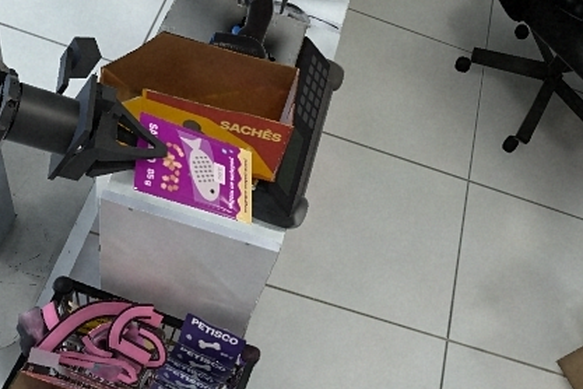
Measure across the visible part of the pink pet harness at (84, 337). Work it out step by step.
Physical span: about 25.0 cm
Opposite edges: (18, 332), (164, 344)
Span in pixels = sqrt((164 - 18)^2 + (344 - 332)^2) = 146 px
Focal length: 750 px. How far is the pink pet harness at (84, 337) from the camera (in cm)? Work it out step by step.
Depth = focal length * physical span / span in pixels = 750 * 25.0 / 146 = 128.4 cm
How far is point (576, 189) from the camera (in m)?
2.60
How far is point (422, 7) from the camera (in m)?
2.84
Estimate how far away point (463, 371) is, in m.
2.13
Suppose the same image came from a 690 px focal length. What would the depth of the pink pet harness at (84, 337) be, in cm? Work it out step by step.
Depth = focal length * physical span / span in pixels = 690 * 25.0 / 146 = 118.2 cm
